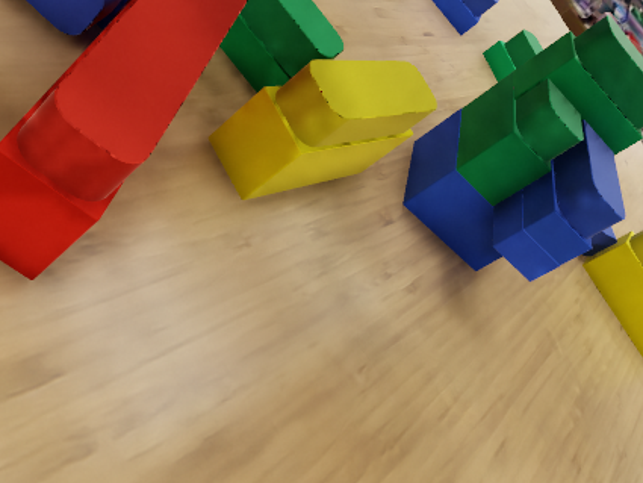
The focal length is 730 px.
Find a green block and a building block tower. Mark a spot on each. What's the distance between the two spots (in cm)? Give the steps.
Green block: at (593, 77), depth ≈ 37.4 cm
Building block tower: at (451, 206), depth ≈ 39.6 cm
Gap in the image plane ≈ 9.7 cm
Depth gap = 39.6 − 37.4 = 2.2 cm
Straight-line distance = √(gap in the image plane² + depth gap²) = √(9.7² + 2.2²) = 9.9 cm
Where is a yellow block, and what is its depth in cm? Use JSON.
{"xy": [309, 108], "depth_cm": 28.1}
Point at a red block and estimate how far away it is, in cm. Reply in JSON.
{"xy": [102, 94], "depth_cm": 19.2}
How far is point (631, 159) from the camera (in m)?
0.835
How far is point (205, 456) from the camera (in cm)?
23.0
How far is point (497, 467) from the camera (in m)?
0.343
